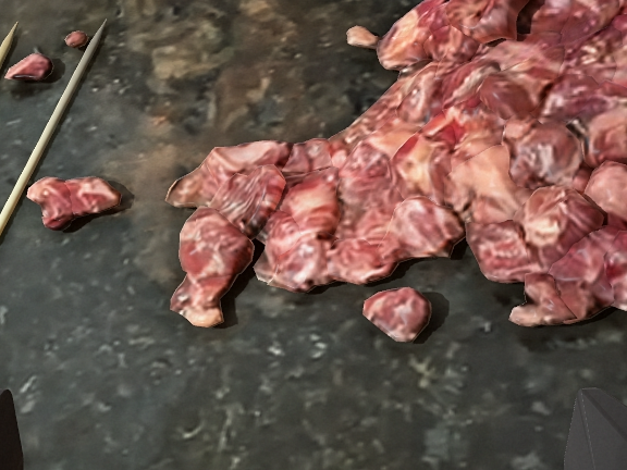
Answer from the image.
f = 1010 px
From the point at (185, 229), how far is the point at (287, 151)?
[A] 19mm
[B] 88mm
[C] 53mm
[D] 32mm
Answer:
C
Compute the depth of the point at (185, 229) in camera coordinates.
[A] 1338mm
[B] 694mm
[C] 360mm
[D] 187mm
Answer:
C
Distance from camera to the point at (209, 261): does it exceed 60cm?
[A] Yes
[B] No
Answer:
B
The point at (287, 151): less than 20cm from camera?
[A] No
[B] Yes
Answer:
A
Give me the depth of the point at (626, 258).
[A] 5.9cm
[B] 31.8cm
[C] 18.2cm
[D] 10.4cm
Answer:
B
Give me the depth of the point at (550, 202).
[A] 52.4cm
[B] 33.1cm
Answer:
B
